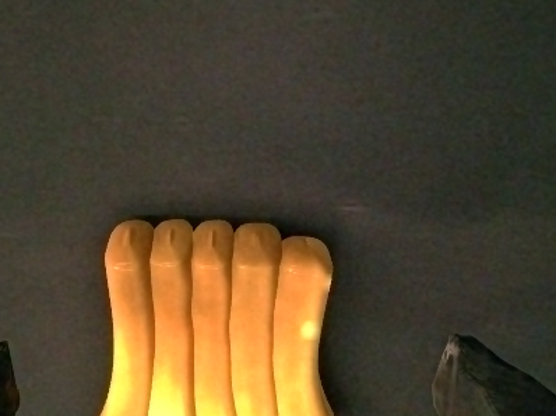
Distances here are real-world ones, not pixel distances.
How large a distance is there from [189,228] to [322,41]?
1.65 inches

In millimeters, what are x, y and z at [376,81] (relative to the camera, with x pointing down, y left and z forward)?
(-22, -17, 141)

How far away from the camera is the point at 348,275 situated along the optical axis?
0.163 m

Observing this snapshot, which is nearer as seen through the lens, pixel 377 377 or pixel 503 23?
pixel 503 23

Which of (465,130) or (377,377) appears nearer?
(465,130)

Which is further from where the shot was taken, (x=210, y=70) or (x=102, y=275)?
(x=102, y=275)

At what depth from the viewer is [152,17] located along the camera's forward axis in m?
0.134

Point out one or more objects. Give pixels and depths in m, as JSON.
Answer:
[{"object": "yellow fries", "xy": [228, 316], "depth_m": 0.152}]

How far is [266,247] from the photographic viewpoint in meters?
0.146

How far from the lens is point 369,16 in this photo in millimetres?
135

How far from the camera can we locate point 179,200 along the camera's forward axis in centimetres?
15.3

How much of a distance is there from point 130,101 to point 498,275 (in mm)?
81

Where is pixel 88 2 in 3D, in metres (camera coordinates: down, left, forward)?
(-0.034, 0.031, 0.133)

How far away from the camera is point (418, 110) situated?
0.144 m

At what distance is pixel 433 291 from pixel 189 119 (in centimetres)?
6.2

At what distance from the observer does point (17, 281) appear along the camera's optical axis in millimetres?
161

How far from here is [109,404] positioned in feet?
0.543

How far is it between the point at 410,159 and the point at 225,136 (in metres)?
0.034
